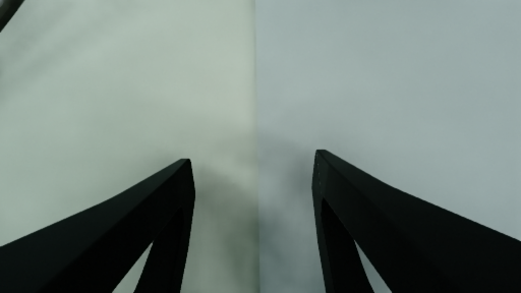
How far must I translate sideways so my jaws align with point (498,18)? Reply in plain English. The side offset from the fingertips to point (498,18) works out to 7.5 centimetres right.
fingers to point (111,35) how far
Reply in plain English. Point (111,35) is located 6.2 centimetres from the end effector's fingertips.
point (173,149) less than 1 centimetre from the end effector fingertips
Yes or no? No.
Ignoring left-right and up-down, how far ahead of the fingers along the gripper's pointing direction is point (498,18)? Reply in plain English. The forward offset of point (498,18) from the gripper's fingertips along the gripper's axis is 2.7 centimetres.
